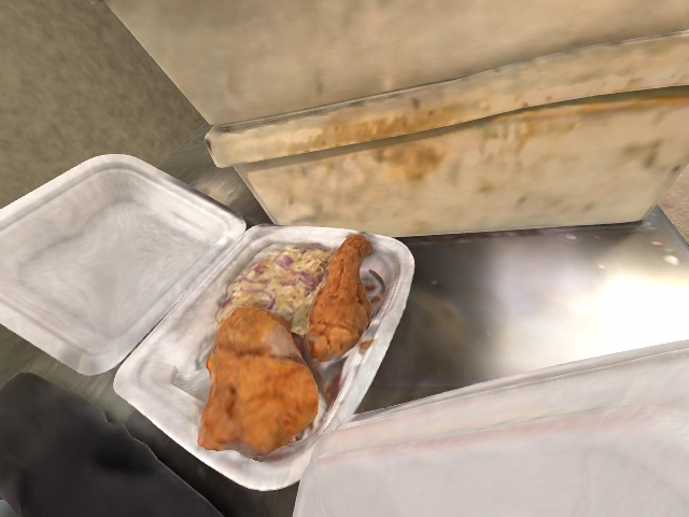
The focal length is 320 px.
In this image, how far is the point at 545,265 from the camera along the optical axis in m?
0.26

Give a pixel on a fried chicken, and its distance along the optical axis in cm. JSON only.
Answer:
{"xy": [342, 283], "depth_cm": 23.7}

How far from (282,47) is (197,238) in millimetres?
233

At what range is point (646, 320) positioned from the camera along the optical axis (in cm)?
21.2

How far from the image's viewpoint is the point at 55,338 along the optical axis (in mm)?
253

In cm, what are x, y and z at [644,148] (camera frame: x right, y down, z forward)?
(20.0, -7.4, 21.5)

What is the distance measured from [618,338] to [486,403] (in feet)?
0.58

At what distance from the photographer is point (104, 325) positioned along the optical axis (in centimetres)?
29.9

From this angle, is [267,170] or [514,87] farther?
[267,170]

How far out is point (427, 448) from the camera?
8.8 cm

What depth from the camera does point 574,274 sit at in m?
0.25

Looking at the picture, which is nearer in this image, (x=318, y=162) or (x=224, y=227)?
(x=318, y=162)

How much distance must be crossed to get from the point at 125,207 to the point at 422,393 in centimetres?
37.5

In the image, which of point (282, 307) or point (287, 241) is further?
point (287, 241)

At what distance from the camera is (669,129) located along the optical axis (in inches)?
8.00

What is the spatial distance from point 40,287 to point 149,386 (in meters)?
0.17

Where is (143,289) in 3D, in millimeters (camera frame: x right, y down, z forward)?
(-203, 31, 325)

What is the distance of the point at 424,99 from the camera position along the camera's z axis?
20.7cm
